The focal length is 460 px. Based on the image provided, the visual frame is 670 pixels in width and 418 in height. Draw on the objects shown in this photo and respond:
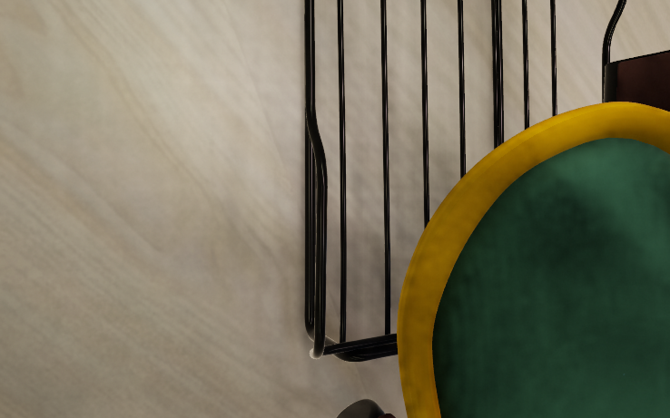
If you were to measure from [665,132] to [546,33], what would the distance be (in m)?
0.155

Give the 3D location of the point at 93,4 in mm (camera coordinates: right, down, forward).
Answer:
(-86, -73, 162)

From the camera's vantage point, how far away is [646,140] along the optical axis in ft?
0.403

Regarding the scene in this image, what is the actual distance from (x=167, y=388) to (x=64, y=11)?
0.140 metres

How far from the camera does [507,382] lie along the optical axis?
106 mm

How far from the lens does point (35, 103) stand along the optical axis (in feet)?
0.506

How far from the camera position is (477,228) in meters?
0.110

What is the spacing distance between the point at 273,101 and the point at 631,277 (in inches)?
5.46

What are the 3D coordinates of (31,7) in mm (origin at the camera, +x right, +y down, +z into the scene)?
(-104, -69, 154)

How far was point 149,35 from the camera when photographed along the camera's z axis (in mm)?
170

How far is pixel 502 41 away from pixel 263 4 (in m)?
0.128

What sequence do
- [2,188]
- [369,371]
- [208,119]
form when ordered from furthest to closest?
[369,371]
[208,119]
[2,188]

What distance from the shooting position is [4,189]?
0.150 meters

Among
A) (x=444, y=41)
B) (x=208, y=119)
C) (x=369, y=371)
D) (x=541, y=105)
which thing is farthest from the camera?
(x=541, y=105)

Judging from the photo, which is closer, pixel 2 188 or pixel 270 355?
pixel 2 188

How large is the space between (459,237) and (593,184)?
0.035 meters

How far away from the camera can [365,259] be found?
8.02 inches

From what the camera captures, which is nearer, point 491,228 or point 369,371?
point 491,228

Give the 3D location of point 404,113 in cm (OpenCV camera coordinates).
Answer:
(3.2, -4.5, 21.4)

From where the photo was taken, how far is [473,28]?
23.2cm

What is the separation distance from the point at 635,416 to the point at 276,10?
184 mm

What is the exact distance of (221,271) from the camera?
178mm

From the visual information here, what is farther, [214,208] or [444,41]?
[444,41]
